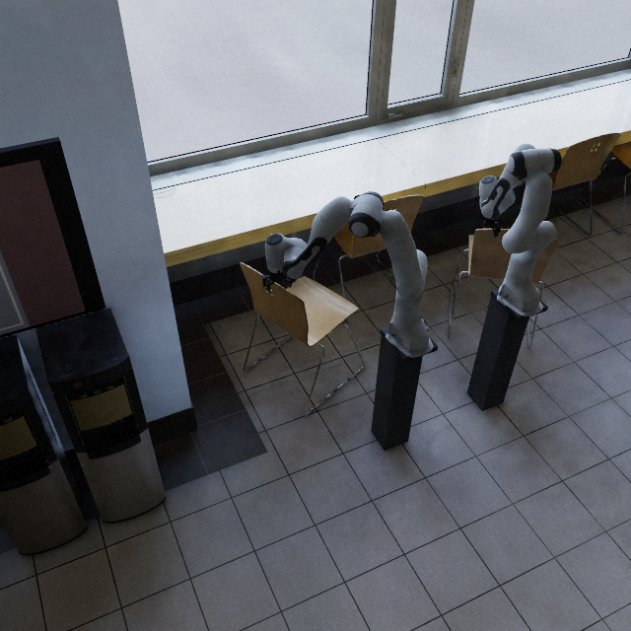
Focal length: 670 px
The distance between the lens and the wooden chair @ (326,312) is 3.51 m.
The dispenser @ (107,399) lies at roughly 2.59 m from the camera.
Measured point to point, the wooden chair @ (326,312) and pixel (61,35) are 1.88 m apart.
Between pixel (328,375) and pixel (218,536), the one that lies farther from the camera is pixel (328,375).
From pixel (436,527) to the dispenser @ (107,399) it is 1.59 m.
